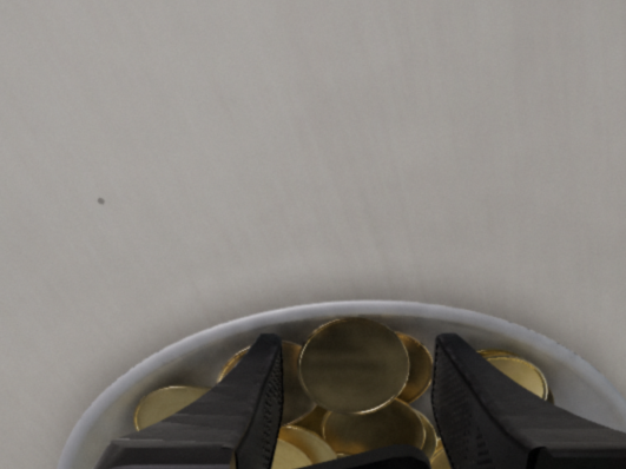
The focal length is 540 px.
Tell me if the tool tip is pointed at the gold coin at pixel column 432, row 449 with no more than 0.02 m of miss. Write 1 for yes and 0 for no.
0
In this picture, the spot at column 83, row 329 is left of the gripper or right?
Left.
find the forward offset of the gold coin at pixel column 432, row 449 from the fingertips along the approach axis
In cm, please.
0.9 cm.
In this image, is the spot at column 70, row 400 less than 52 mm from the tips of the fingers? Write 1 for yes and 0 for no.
0
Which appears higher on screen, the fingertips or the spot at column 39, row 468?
The fingertips.
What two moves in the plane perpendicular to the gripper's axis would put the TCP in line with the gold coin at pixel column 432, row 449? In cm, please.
Right 2.6 cm / down 3.7 cm.
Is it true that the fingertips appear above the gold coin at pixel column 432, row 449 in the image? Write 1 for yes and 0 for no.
1.
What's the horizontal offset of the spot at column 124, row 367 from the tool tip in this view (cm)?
Left 7.3 cm.
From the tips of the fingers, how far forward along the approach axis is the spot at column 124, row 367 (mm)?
12 mm.
